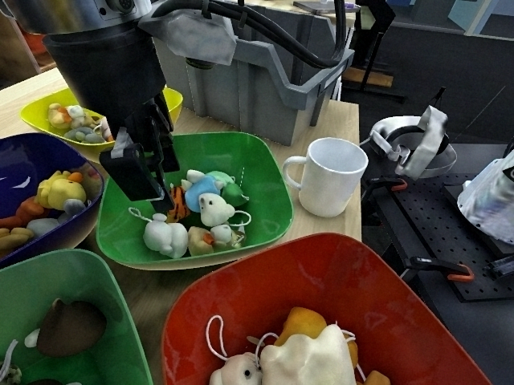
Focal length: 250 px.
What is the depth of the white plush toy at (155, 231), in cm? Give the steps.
Physical size ≈ 4.1 cm
Endpoints: (149, 248), (163, 214)
Apparent size = √((163 − 149)² + (248 − 214)²) = 37 px
Depth = focal length × physical size / apparent size = 250 × 4.1 / 37 = 27.7 cm
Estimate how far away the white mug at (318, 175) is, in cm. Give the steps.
Physical size ≈ 10.9 cm
Endpoints: (303, 206), (338, 138)
Apparent size = √((338 − 303)² + (206 − 138)²) = 76 px
Depth = focal length × physical size / apparent size = 250 × 10.9 / 76 = 35.9 cm
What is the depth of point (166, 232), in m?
0.284
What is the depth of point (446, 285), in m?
0.427
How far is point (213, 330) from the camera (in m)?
0.226
